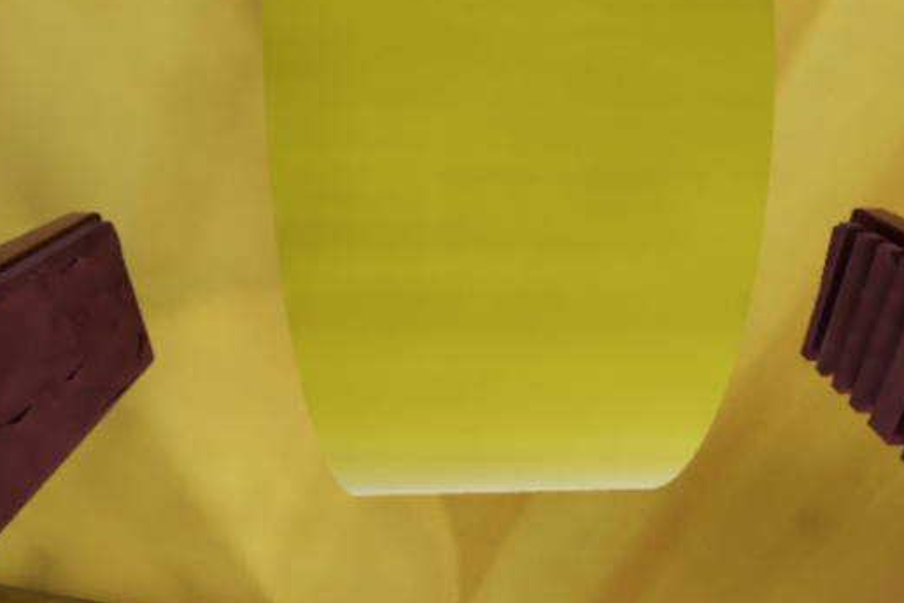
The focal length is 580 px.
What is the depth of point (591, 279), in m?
0.062
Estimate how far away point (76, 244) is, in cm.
6.6
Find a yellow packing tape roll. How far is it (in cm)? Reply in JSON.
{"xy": [512, 195], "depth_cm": 5.9}
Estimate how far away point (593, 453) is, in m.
0.079
